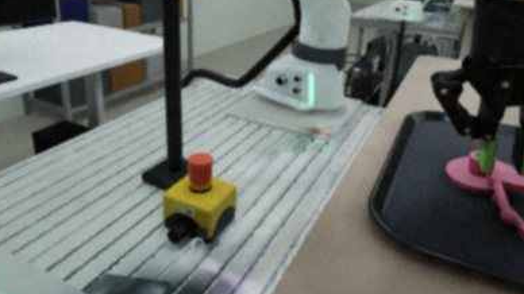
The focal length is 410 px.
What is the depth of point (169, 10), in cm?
58.1
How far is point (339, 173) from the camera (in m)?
0.73
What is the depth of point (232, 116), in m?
0.93
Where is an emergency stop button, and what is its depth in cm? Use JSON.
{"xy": [212, 212], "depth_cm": 52.9}
